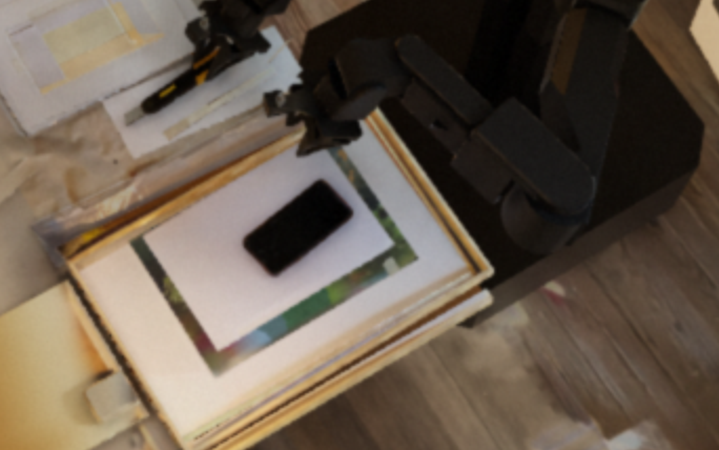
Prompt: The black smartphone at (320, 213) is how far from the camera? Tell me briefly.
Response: Approximately 2.40 m.

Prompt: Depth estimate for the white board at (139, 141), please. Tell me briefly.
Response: I'd estimate 2.45 m.

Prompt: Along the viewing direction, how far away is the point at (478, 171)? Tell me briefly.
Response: Estimated at 2.16 m.

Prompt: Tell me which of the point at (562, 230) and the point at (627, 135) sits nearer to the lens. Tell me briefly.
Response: The point at (562, 230), it seems.

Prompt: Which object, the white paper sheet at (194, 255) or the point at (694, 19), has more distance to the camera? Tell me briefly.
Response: My answer is the point at (694, 19).

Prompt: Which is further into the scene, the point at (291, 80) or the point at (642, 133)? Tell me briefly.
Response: The point at (642, 133) sits farther back.

